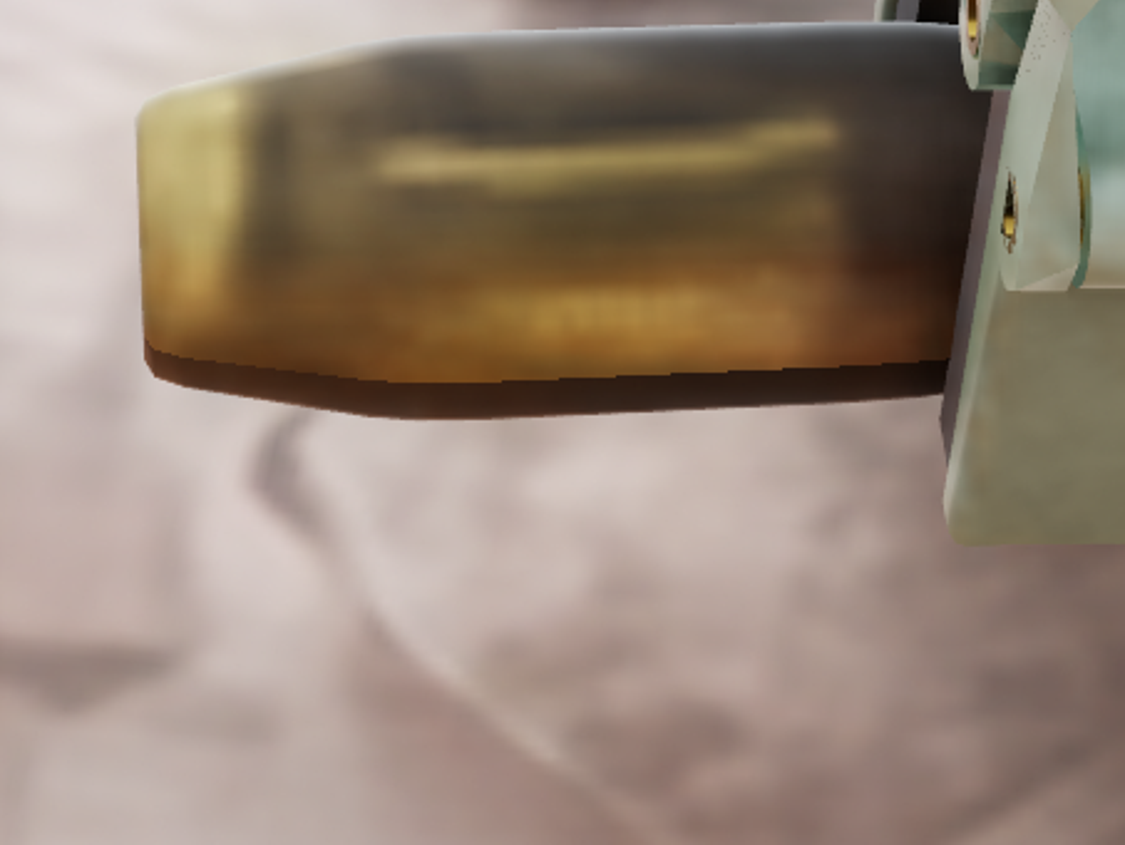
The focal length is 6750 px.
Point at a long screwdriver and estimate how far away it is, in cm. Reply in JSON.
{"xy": [711, 197], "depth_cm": 50.7}
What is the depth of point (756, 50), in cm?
51.4
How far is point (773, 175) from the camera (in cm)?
50.8
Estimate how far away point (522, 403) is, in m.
0.514
